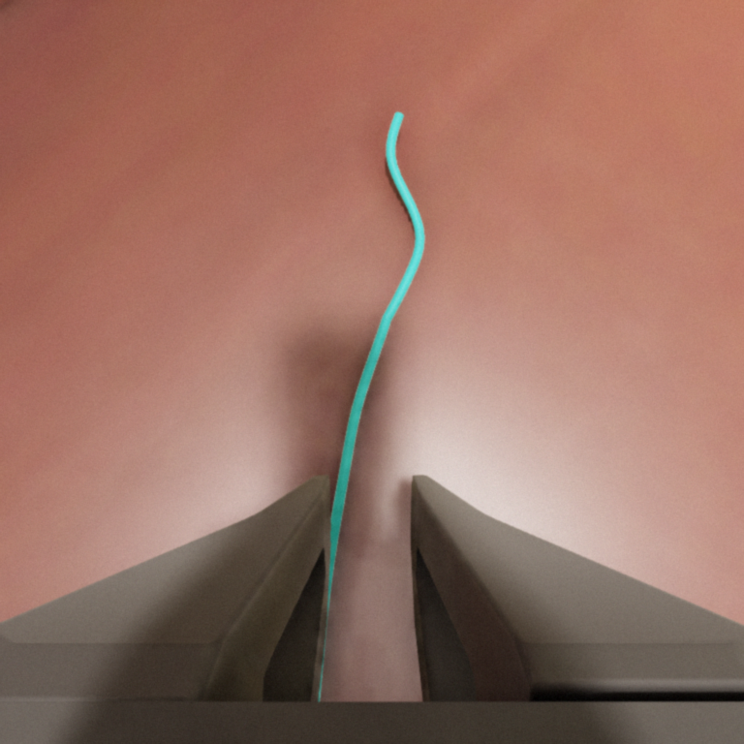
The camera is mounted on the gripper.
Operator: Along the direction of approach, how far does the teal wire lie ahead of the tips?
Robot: 0.029 metres
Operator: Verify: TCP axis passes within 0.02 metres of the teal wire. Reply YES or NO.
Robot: YES
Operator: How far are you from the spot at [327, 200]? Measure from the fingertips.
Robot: 0.079 metres
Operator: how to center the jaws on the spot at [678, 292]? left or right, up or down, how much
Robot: right: 0.074 metres, up: 0.029 metres
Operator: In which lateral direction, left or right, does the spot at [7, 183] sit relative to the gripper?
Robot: left
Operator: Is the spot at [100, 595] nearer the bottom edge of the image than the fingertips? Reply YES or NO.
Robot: YES
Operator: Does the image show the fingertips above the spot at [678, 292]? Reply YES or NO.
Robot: NO
